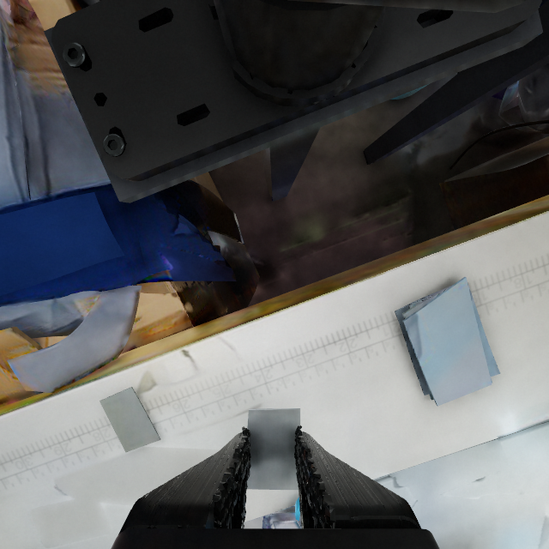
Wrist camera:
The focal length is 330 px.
How far back from the lens is the blue fabric strip seen at (47, 245)?
=> 7.9 inches
How far from the surface at (496, 29) is the pale blue rectangle seen at (457, 348)?
=> 5.9 inches
camera to the surface at (413, 536) distance pls
=> 2.8 inches
How far do you reckon the blue fabric strip seen at (47, 245) is from the surface at (413, 536)?
=> 9.0 inches
Is the surface at (127, 187) nearer the camera than the surface at (495, 463) is?
=> yes
In terms of depth, which comes first from the camera: the pale blue rectangle seen at (457, 348) or the surface at (74, 24)?
=> the surface at (74, 24)
Estimate depth: the surface at (56, 36).
=> 5.4 inches
